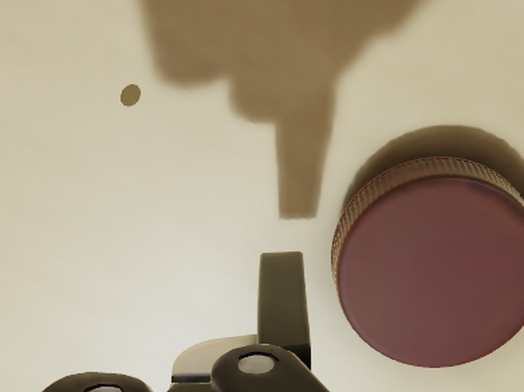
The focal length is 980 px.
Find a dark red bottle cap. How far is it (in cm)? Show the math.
Pixel: (469, 262)
Opposite edges: (390, 168), (483, 355)
Size in the image = sqrt((483 - 390)^2 + (355 - 168)^2) = 209 px
Real size: about 4.1 cm
Depth = focal length * real size / size in the image = 980 * 4.1 / 209 = 19.2 cm
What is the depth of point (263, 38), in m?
0.18
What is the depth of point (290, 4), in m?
0.17
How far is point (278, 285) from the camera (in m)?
0.15
